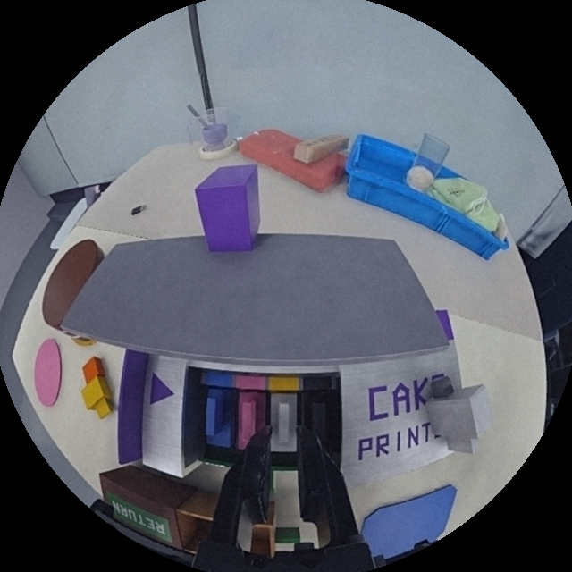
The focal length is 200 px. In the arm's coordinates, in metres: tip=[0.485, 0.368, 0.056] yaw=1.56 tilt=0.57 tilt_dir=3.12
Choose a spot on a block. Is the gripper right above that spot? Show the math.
Block: pixel (310, 151)
Going straight down, the gripper lands at: (284, 424)
Offset right in the picture ≈ 0.041 m
Offset up in the picture ≈ 0.367 m
Picture right, in the arm's axes = (cos(yaw), sin(yaw)) = (cos(1.56), sin(1.56)) = (0.011, 1.000)
Picture up, in the arm's axes = (-sin(yaw), cos(yaw)) = (-1.000, 0.011)
Move = offset right × picture right + offset up × picture up = 0.041 × (0.011, 1.000) + 0.367 × (-1.000, 0.011) = (-0.367, 0.045) m
New position = tip + move = (0.485, 0.368) + (-0.367, 0.045) = (0.118, 0.413) m
Distance to move = √((-0.367)² + 0.045²) = 0.370 m
Lined up (within 0.02 m)? 0.370 ≥ 0.02, so no
